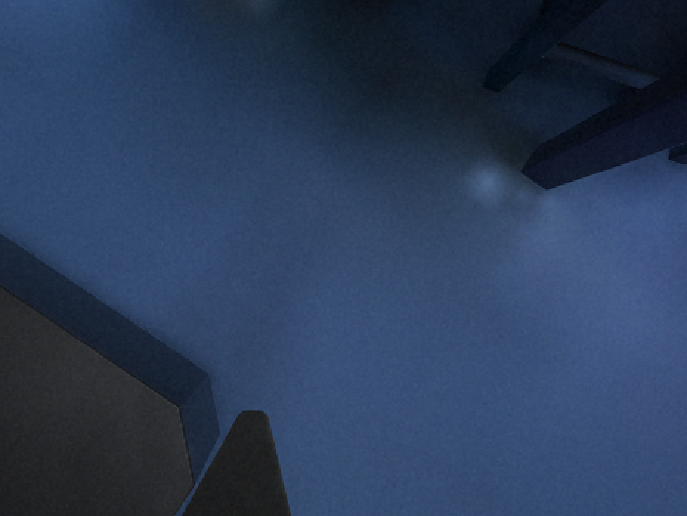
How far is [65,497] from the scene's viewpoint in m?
0.627

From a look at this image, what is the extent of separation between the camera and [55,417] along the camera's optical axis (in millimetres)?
627

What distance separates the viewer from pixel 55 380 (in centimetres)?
62.8

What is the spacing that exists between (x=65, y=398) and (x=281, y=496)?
24.91 inches

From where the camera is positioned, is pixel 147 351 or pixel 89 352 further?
pixel 147 351

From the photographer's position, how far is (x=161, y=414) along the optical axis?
63.6 cm

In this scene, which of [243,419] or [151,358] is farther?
[151,358]

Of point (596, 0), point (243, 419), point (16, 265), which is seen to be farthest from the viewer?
point (16, 265)

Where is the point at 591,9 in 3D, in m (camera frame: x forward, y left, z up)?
(0.633, -0.253, 0.254)

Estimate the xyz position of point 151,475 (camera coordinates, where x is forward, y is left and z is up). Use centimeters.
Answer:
(63.4, 21.0, -23.6)

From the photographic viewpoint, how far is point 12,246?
2.641 ft

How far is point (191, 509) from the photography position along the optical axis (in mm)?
78

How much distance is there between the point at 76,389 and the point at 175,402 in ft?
0.356

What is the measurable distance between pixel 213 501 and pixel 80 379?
621 mm

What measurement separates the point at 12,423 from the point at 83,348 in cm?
11.2

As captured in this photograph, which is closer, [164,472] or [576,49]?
[164,472]

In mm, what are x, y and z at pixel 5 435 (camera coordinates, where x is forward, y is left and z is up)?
(623, 368, -193)

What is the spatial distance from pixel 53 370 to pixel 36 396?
35mm

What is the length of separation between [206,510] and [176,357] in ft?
2.554

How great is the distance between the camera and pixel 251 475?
86 millimetres

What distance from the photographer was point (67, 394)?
0.629 m

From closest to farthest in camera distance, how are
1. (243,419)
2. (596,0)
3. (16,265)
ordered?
1. (243,419)
2. (596,0)
3. (16,265)

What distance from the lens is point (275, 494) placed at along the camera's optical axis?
0.082 metres
